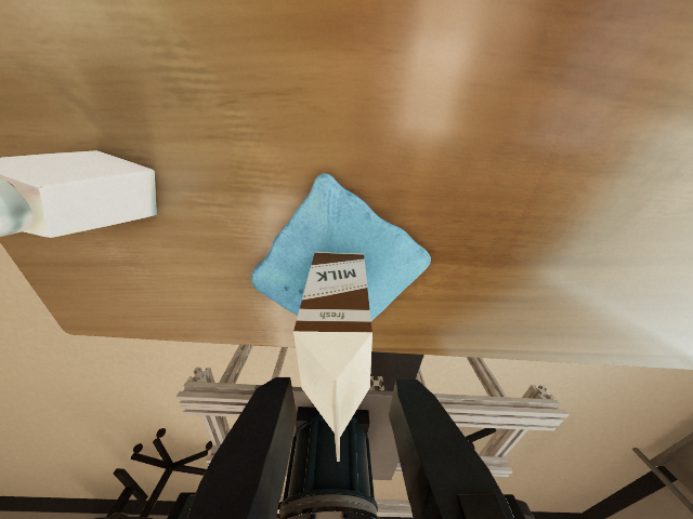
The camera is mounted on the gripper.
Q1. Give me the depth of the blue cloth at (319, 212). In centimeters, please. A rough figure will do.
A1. 15 cm.

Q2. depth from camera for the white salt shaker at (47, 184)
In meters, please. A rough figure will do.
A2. 0.10 m.

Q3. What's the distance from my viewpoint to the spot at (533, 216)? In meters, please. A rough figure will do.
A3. 0.16 m.

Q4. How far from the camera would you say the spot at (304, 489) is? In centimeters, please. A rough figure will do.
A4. 20 cm.

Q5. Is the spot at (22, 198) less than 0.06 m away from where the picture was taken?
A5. No.

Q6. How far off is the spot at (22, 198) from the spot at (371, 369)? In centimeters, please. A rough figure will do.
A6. 66 cm.

